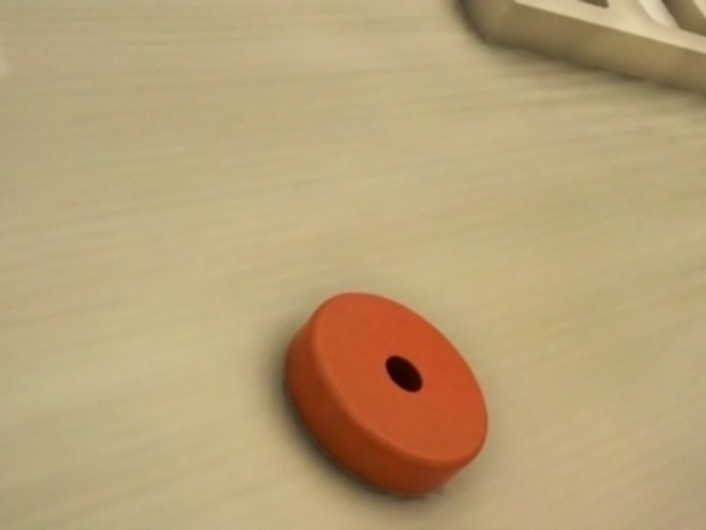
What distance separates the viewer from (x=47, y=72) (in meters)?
0.277

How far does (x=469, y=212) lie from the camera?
331 millimetres

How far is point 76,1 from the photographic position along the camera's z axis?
0.975 ft

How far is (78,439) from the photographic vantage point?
0.223m

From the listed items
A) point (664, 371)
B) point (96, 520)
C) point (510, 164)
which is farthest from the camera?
point (510, 164)

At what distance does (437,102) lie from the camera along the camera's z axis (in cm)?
35.6

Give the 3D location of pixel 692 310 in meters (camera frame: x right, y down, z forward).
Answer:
(0.080, 0.011, 0.362)

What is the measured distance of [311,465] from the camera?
0.816 ft

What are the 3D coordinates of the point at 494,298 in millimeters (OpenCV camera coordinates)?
(29, 7, 314)

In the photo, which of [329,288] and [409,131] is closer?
[329,288]

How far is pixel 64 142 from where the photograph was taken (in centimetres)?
26.7

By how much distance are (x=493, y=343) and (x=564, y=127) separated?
0.332 feet

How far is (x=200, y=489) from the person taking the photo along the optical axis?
23.1 centimetres

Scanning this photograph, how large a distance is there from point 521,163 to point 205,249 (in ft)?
0.374

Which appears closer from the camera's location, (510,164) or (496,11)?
(510,164)

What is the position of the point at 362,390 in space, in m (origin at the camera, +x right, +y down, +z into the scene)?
(0.002, 0.021, 0.251)

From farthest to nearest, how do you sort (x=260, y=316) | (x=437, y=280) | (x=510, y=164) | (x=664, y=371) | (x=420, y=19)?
(x=420, y=19) > (x=510, y=164) > (x=664, y=371) > (x=437, y=280) > (x=260, y=316)

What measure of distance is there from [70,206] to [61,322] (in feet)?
0.089

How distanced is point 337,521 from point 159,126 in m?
0.086

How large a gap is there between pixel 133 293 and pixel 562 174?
149mm

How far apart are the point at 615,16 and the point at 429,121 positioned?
94 millimetres

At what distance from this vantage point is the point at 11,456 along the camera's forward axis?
0.214 metres

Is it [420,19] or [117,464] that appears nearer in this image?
[117,464]
